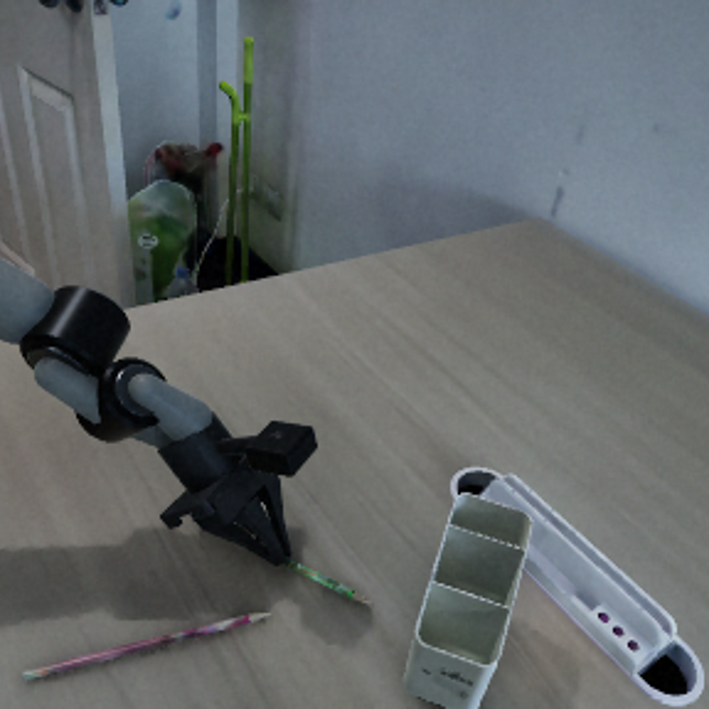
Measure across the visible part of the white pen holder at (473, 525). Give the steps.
Physical size ≈ 6.4 cm
Opposite edges: (426, 591), (509, 616)
Size in the image = √((509 - 426)² + (616 - 591)²) = 87 px
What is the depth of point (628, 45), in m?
1.14
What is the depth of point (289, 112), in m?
2.01
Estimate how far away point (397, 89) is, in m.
1.62
